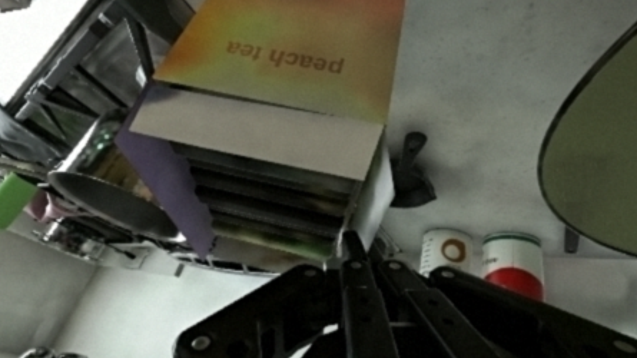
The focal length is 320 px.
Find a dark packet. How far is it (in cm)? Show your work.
Pixel: (284, 232)
Endpoints: (210, 213), (334, 242)
Size in the image = √((334 - 210)² + (242 - 213)²) = 127 px
Physical size ≈ 7.8 cm
Depth = focal length × physical size / size in the image = 320 × 7.8 / 127 = 19.7 cm
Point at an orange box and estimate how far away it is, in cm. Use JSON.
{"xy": [242, 37], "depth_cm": 13.2}
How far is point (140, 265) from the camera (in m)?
1.247
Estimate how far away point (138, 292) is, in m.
1.194
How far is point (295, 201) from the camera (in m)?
0.155
